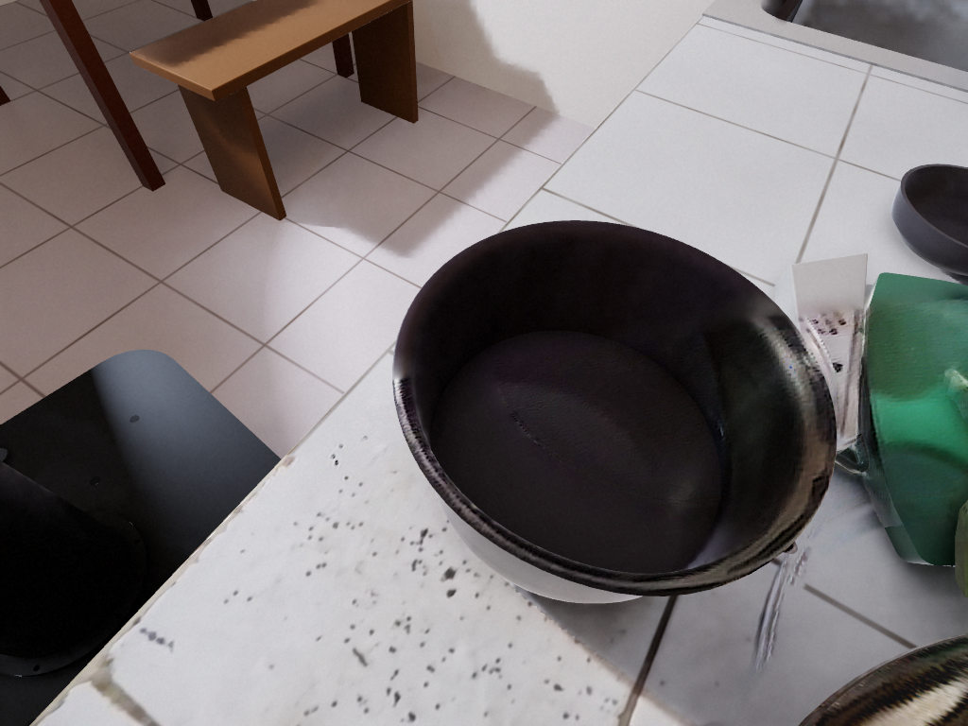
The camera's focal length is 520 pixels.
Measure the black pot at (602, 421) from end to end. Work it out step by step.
Real size ≈ 17.0 cm
Edge pixels: (402, 431), (826, 384)
Size in pixels = √((826 - 402)² + (431 - 384)²) = 427 px
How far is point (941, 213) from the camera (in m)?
0.435
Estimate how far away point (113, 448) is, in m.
0.763
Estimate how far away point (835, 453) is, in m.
0.191
